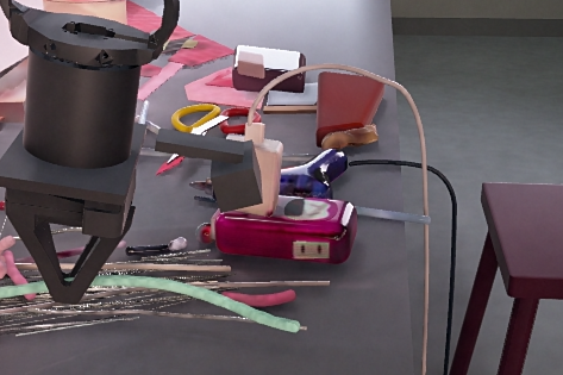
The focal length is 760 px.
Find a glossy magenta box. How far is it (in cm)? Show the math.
Location: (321, 238)
Opposite edges: (210, 221), (355, 233)
Apparent size = √((355 − 210)² + (233 − 221)²) = 145 px
True size ≈ 11.3 cm
Depth = focal length × true size ÷ apparent size = 760 × 11.3 ÷ 145 = 59.2 cm
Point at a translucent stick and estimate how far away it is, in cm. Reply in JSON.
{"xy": [373, 212], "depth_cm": 66.5}
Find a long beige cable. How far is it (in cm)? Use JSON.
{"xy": [250, 118], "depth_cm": 57.4}
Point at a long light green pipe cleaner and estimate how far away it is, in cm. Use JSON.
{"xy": [119, 280], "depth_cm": 45.5}
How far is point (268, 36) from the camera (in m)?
1.300
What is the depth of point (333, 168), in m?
0.724
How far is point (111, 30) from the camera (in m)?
0.403
